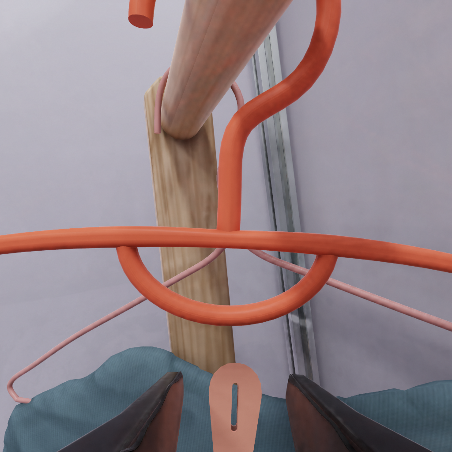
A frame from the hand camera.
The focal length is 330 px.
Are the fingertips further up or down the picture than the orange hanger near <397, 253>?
The fingertips are further down in the picture.
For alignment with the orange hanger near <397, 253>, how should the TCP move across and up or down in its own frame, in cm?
Shift it 4.5 centimetres right and 4.1 centimetres up.
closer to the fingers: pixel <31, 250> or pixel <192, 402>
It would be pixel <31, 250>.
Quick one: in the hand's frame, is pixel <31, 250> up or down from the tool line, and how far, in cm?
Shift 4.1 centimetres up.
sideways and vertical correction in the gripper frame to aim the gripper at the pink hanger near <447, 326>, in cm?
Move 9.3 centimetres right and 1.6 centimetres down.
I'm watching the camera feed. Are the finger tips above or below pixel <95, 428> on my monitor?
The finger tips appear above pixel <95, 428> in the photo.
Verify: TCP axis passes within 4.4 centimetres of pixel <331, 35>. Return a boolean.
false
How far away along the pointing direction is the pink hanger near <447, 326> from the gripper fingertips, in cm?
I'd say 3.2 centimetres.
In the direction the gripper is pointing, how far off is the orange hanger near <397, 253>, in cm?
Roughly 0.7 centimetres ahead of the tips.
